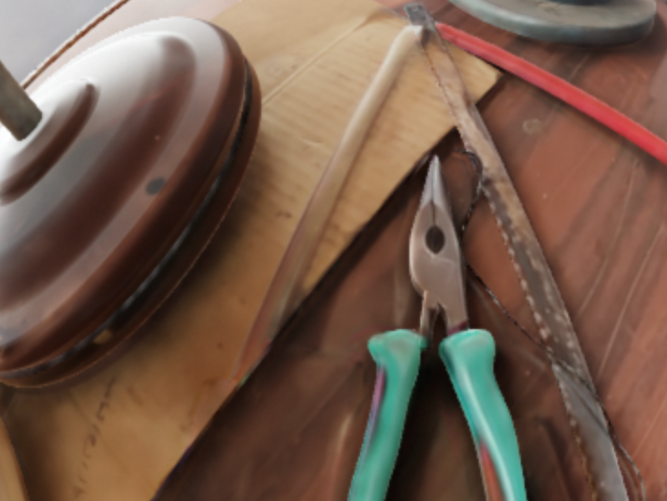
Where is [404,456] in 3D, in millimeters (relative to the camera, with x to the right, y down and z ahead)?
(20, 63, 119)

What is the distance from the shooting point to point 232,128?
5.29 inches

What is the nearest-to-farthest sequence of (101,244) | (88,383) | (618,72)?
(101,244)
(88,383)
(618,72)

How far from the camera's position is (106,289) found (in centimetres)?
11.0

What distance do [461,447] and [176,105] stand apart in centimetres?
14.3

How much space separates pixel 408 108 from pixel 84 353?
0.508ft

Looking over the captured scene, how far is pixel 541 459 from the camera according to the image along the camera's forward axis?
110 mm

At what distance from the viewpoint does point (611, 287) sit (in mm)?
130

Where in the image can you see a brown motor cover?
(128, 114)

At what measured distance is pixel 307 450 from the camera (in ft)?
0.412

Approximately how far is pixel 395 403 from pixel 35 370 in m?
0.119

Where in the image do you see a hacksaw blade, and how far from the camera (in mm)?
(560, 337), 124 mm

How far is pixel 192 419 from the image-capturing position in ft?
0.434

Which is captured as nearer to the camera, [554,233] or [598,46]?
[554,233]

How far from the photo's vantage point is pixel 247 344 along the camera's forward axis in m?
0.140

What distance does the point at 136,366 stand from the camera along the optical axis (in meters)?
0.143

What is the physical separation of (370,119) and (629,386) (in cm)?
14.5

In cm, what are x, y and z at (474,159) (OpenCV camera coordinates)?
(5.5, -3.6, 16.0)

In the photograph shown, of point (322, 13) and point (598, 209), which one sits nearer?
point (598, 209)
